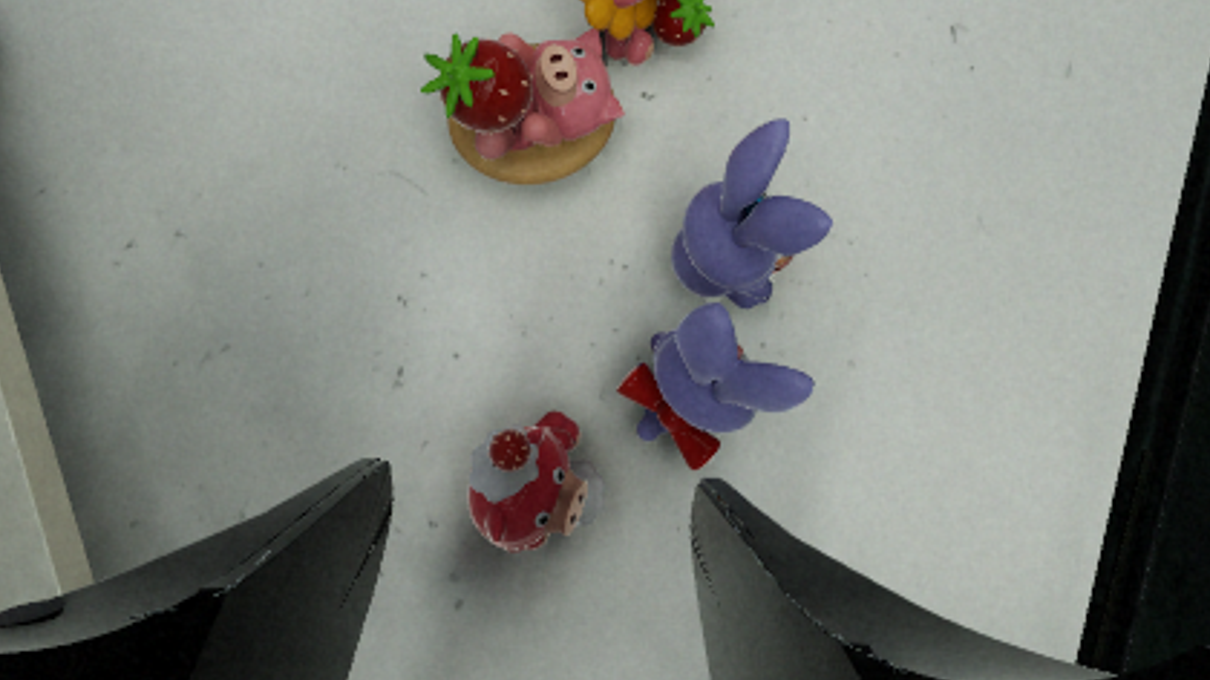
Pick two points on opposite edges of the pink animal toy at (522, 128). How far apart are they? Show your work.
Physical size ≈ 5.0 cm
Opposite edges: (521, 40), (524, 184)
Size in the image = √((524 - 521)² + (184 - 40)²) = 144 px
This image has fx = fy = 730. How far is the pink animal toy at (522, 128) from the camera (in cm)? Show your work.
Depth = focal length × physical size / size in the image = 730 × 5.0 / 144 = 25.3 cm
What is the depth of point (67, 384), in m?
0.26
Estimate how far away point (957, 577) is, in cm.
26.4
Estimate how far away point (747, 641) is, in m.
0.10
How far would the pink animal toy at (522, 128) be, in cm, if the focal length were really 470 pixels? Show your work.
Depth = focal length × physical size / size in the image = 470 × 5.0 / 144 = 16.3 cm
